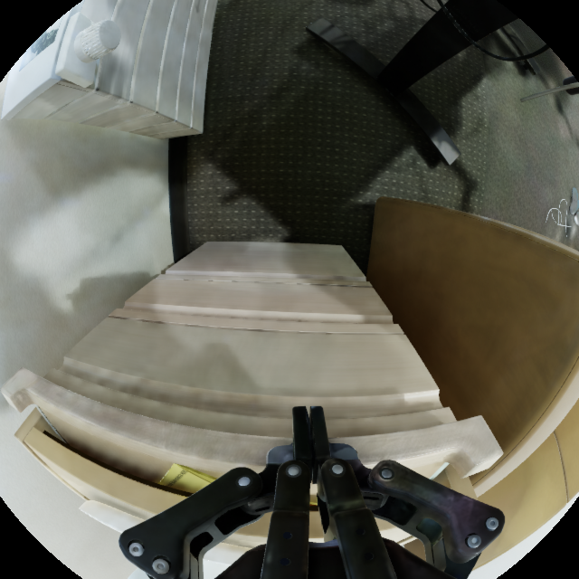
the surface at (x=461, y=209) observed depth (cm):
69
distance from the surface at (x=97, y=254) to the surface at (x=285, y=53) (cm):
76
the surface at (x=113, y=399) depth (from camera) (cm):
15
camera distance the surface at (x=128, y=255) minus the surface at (x=18, y=350) (cm):
27
camera depth of the surface at (x=97, y=254) (cm):
35
est. distance the surface at (x=128, y=255) to the surface at (x=113, y=399) (cm):
39
straight-line distance the surface at (x=461, y=209) to the surface at (x=333, y=17) (cm):
81
the surface at (x=333, y=17) camera depth (cm):
43
